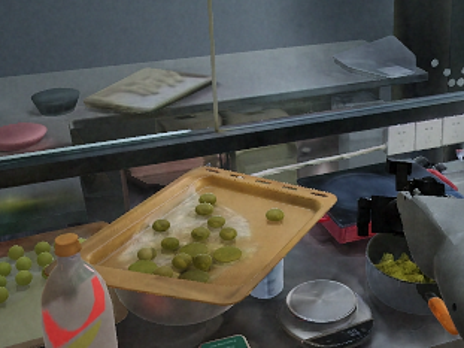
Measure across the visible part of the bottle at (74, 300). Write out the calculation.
Physical span ≈ 10.5 cm
Edge pixels: (40, 300), (111, 300)
Apparent span = 111 - 40 = 71 px
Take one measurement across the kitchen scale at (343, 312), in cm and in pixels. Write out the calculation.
Physical span ≈ 18.1 cm
Edge pixels: (277, 313), (371, 313)
Apparent span = 371 - 277 = 94 px
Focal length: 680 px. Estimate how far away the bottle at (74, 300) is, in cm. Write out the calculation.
Distance from the camera = focal length × physical span / apparent span = 680 × 10.5 / 71 = 100.6 cm
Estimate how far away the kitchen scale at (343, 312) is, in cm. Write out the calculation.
Distance from the camera = focal length × physical span / apparent span = 680 × 18.1 / 94 = 130.9 cm
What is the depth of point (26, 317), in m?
1.319
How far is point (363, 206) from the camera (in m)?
1.206
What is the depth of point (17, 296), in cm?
138.4
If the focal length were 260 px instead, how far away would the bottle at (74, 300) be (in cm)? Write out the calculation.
Distance from the camera = focal length × physical span / apparent span = 260 × 10.5 / 71 = 38.5 cm
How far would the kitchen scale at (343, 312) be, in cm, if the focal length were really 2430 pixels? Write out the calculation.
Distance from the camera = focal length × physical span / apparent span = 2430 × 18.1 / 94 = 467.9 cm
